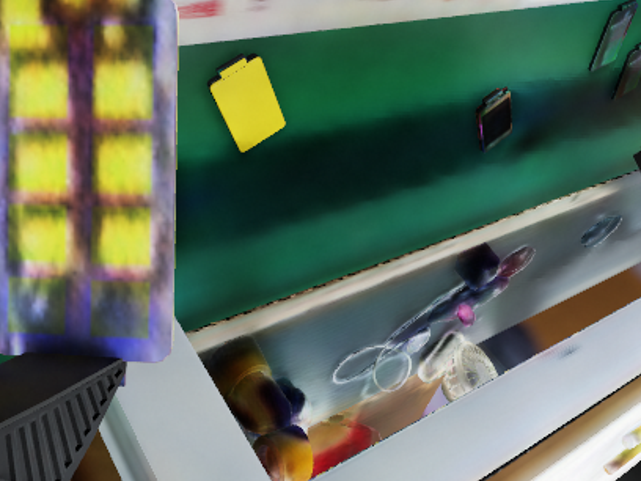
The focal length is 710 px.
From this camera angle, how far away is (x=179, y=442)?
0.917 feet

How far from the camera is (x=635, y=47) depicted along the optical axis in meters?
0.979

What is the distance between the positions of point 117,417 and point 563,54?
2.556ft

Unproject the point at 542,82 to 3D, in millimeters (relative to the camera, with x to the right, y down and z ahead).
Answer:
(289, -205, 908)

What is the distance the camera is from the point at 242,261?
2.662 ft

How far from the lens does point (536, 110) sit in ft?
3.125

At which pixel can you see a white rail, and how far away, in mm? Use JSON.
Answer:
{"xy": [443, 0], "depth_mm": 680}

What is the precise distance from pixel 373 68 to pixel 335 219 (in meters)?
0.218

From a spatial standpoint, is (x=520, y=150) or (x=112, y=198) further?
(x=520, y=150)

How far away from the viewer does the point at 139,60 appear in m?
0.184

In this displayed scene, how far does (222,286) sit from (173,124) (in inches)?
25.57

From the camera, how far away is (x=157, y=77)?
0.604 feet

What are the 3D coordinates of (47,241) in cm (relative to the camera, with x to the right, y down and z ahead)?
(-7.2, 0.0, 19.2)

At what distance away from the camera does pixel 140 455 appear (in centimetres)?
27.3

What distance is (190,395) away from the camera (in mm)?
294

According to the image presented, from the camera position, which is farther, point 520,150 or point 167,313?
point 520,150

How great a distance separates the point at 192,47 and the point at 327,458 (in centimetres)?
103.3

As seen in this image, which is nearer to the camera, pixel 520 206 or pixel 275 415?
pixel 275 415
